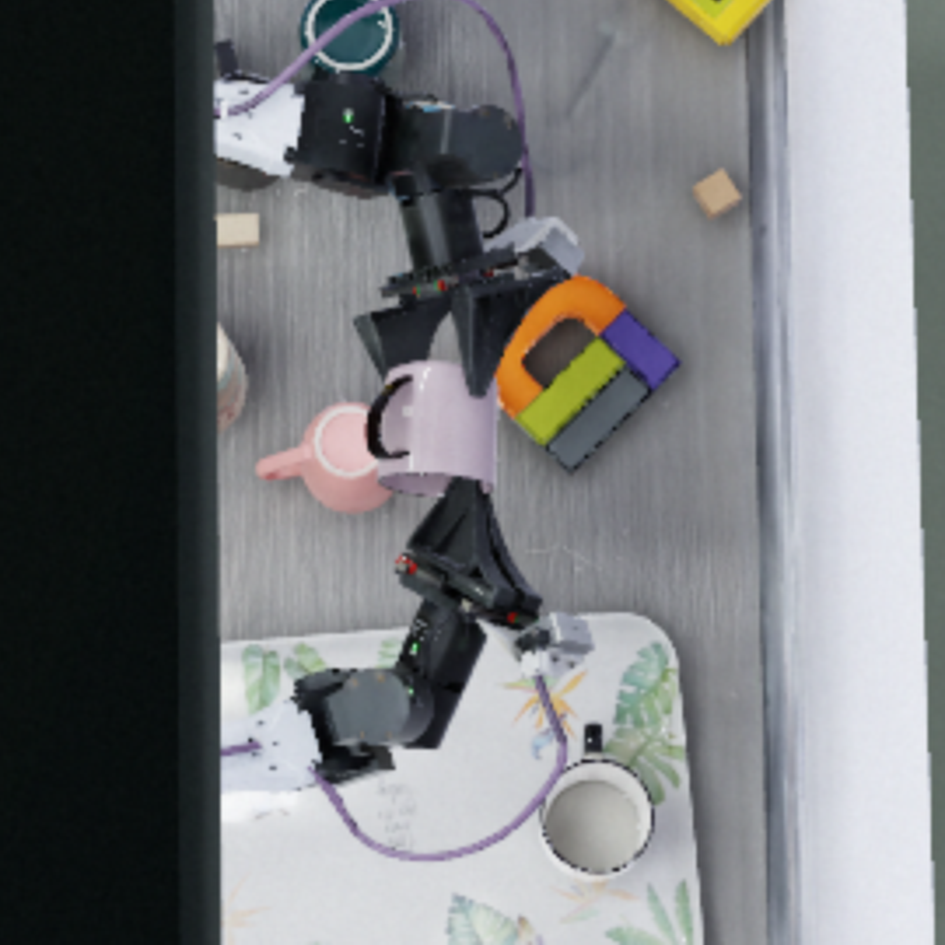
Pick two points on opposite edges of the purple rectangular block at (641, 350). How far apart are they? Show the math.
Real span ≈ 6.4 cm
Edges: (612, 322), (668, 377)
Span in the image = √((668 − 612)² + (377 − 322)²) = 78 px
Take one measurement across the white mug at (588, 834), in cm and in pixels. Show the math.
Real span ≈ 9.6 cm
Edges: (567, 873), (627, 767)
Span in the image = √((627 − 567)² + (873 − 767)²) = 122 px
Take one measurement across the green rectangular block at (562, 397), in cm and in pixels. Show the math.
Real span ≈ 9.4 cm
Edges: (528, 431), (610, 350)
Span in the image = √((610 − 528)² + (431 − 350)²) = 115 px
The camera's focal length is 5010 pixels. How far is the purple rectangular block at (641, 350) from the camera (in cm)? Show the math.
Depth = focal length × real span / span in the image = 5010 × 6.4 / 78 = 411.1 cm
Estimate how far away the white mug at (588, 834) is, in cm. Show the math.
Depth = focal length × real span / span in the image = 5010 × 9.6 / 122 = 394.2 cm
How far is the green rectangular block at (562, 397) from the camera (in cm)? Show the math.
Depth = focal length × real span / span in the image = 5010 × 9.4 / 115 = 409.5 cm
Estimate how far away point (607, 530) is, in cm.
405.6
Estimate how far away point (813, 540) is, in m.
3.934
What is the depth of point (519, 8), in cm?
414.9
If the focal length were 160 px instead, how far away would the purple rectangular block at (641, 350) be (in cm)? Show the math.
Depth = focal length × real span / span in the image = 160 × 6.4 / 78 = 13.1 cm
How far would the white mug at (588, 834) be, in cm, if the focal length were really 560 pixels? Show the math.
Depth = focal length × real span / span in the image = 560 × 9.6 / 122 = 44.1 cm
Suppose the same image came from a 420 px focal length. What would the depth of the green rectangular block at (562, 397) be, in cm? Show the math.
Depth = focal length × real span / span in the image = 420 × 9.4 / 115 = 34.3 cm
